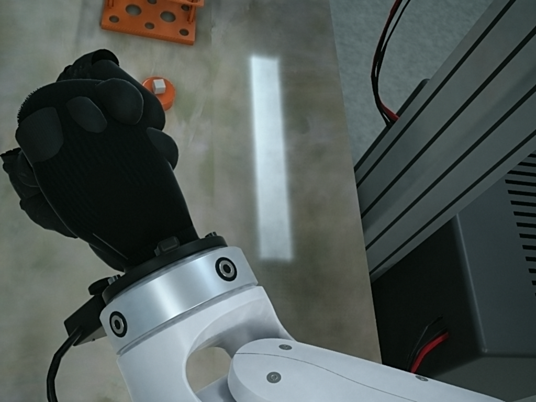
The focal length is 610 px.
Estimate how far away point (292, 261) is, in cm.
56.8
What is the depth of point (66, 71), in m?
0.39
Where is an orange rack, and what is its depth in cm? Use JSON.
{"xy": [110, 7], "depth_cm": 63.4}
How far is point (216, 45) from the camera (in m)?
0.67
